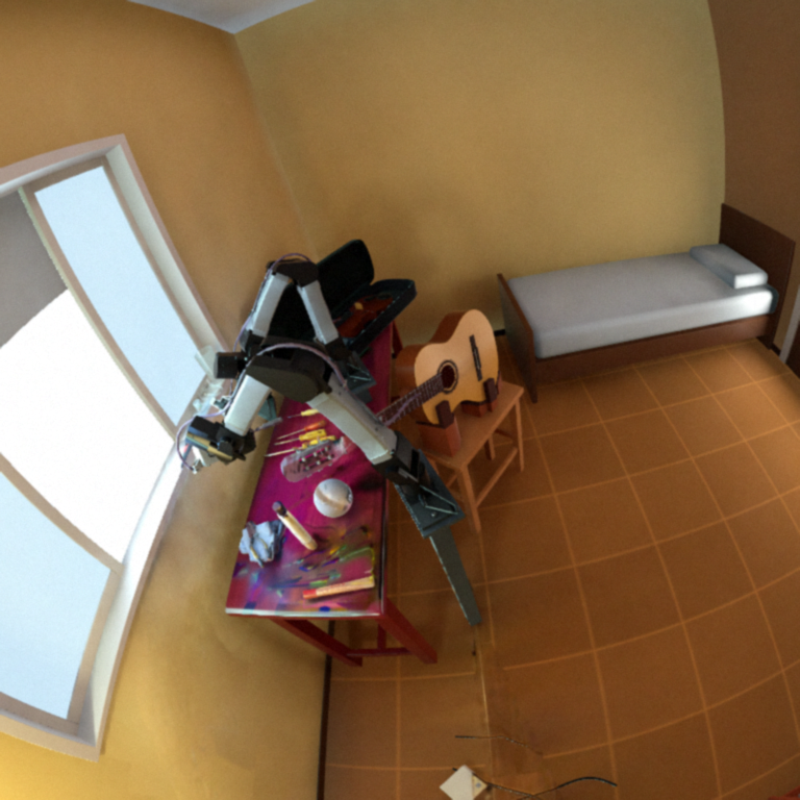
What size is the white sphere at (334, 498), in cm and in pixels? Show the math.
True size ≈ 10.0 cm
Opposite edges: (313, 498), (351, 498)
Size in the image = 351 − 313 = 38 px
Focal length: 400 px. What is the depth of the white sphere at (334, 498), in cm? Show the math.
Distance = focal length × true size / size in the image = 400 × 10.0 / 38 = 105.3 cm
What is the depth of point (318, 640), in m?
1.16
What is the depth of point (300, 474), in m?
1.06
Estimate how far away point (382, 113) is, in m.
1.93
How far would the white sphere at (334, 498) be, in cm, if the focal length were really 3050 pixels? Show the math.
Distance = focal length × true size / size in the image = 3050 × 10.0 / 38 = 802.6 cm
